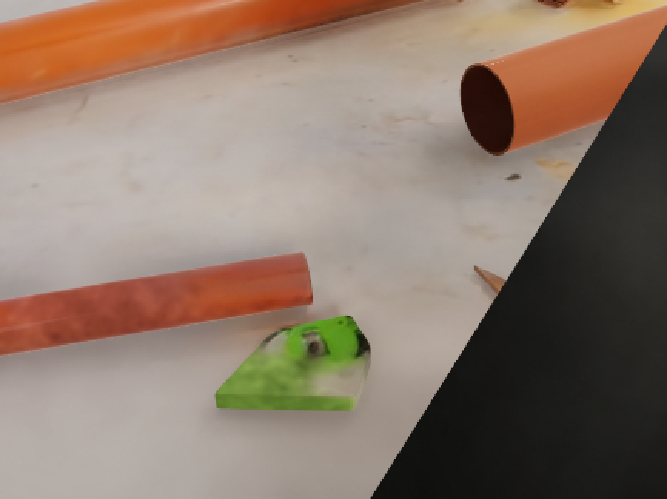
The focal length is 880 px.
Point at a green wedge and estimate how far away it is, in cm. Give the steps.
Position in the image: (288, 375)
Edge pixels: (242, 363), (371, 363)
Apparent size = 371 - 242 = 129 px
True size ~ 11.4 cm
Depth = focal length * true size / apparent size = 880 * 11.4 / 129 = 77.8 cm
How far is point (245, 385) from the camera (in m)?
0.77
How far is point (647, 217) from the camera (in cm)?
36.3
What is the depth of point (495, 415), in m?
0.30
